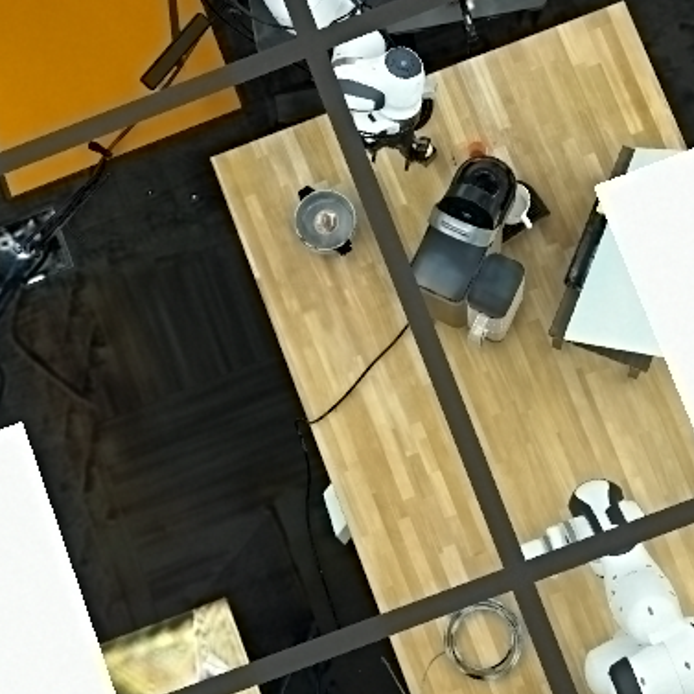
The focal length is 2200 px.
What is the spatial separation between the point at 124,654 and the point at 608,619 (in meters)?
0.946

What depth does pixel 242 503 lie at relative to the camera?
5.157m

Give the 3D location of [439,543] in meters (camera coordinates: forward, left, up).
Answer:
(4.380, -0.181, -0.389)

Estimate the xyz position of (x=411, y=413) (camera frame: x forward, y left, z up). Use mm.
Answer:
(4422, -128, -132)

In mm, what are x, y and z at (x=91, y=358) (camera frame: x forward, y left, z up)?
(5230, 611, -27)

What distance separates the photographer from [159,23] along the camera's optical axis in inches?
210.43

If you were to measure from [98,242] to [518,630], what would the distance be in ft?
5.068

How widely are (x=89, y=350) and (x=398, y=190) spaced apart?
1.085 metres

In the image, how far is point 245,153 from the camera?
14.839 feet

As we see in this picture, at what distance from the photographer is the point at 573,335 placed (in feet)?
13.780

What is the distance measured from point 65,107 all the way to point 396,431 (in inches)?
55.86

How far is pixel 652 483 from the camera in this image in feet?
14.349

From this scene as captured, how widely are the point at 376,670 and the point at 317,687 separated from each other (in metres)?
0.140

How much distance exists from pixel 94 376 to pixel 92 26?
869 mm

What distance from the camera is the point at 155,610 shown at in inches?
202.01

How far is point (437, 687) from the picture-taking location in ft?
14.234

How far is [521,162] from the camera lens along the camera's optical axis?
4485 mm

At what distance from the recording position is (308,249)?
14.714 ft
